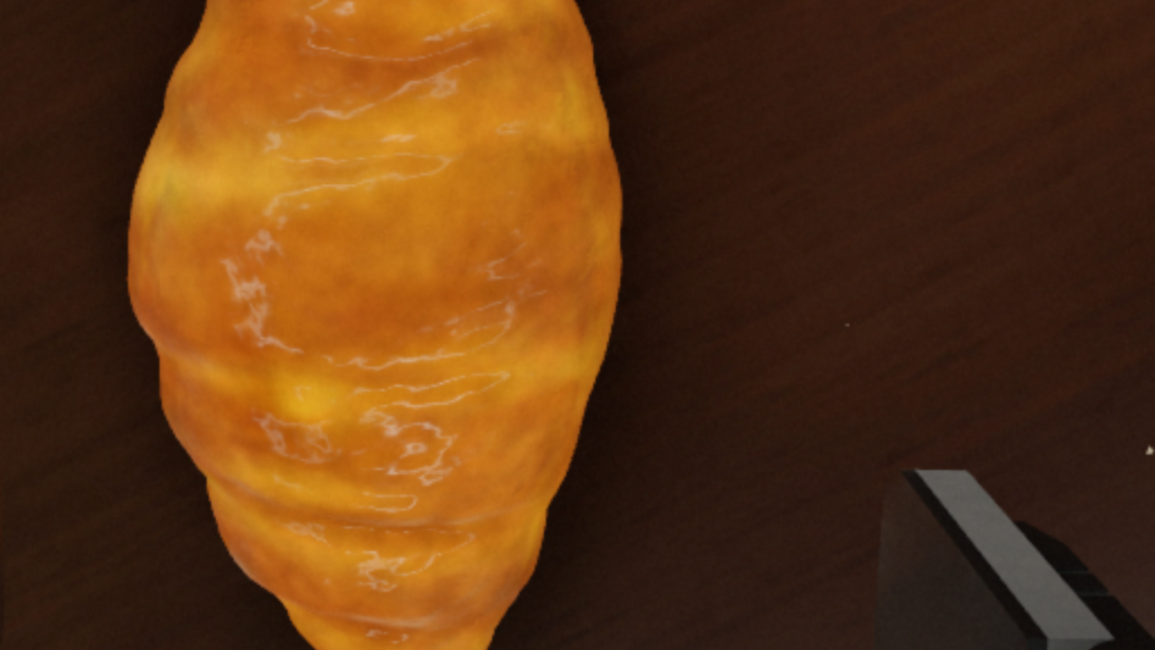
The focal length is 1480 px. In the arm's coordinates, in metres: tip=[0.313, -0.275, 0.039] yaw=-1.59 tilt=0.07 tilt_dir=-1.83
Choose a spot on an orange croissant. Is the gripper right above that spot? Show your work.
Orange croissant: at (443, 190)
Where the gripper would land: (432, 377)
Offset right in the image: about 0.001 m
Offset up in the image: about 0.026 m
Image right, in the arm's axes = (cos(yaw), sin(yaw)) = (cos(-1.59), sin(-1.59)) = (-0.019, -1.000)
Image up, in the arm's axes = (-sin(yaw), cos(yaw)) = (1.000, -0.019)
Move = offset right * image right + offset up * image up = 0.001 * (-0.019, -1.000) + 0.026 * (1.000, -0.019) = (0.026, -0.001) m
Goal = tip + move = (0.313, -0.275) + (0.026, -0.001) = (0.339, -0.276) m
Length of the move = sqrt(0.026^2 + (-0.001)^2) = 0.026 m
Lined up (within 0.02 m)? 0.026 >= 0.02, so no
